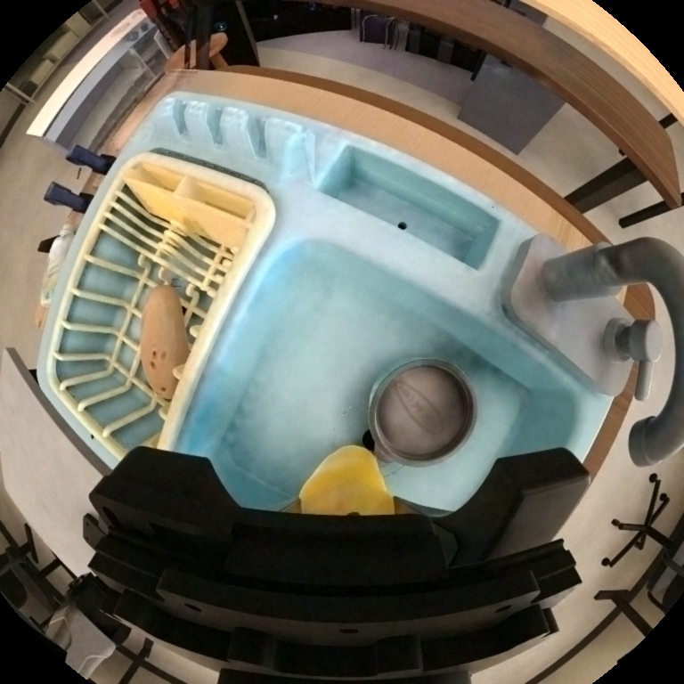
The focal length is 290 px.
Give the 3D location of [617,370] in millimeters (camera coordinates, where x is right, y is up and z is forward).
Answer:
(167, -17, 120)

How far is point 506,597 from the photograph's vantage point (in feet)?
0.070

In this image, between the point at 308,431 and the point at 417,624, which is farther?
the point at 308,431

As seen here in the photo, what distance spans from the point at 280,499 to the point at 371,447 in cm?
8.2

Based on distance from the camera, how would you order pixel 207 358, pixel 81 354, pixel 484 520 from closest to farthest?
pixel 484 520 < pixel 207 358 < pixel 81 354

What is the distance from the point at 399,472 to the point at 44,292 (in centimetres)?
40.3

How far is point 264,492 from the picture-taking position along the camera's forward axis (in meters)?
0.188

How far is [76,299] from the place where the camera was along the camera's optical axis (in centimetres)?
14.7

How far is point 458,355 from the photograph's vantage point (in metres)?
0.189

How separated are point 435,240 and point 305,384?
128 millimetres

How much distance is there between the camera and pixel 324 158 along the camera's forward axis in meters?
0.135

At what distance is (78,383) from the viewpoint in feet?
0.517

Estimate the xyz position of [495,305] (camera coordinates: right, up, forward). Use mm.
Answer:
(78, 18, 134)

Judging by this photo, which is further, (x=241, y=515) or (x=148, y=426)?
(x=148, y=426)

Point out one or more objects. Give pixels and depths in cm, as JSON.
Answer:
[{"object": "blue clamp", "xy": [57, 196], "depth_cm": 18.7}, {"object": "yellow dish rack", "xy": [207, 215], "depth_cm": 13.9}]

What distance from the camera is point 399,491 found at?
194 mm

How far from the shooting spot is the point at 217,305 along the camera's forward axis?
0.131 meters

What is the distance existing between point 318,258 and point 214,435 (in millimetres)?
132
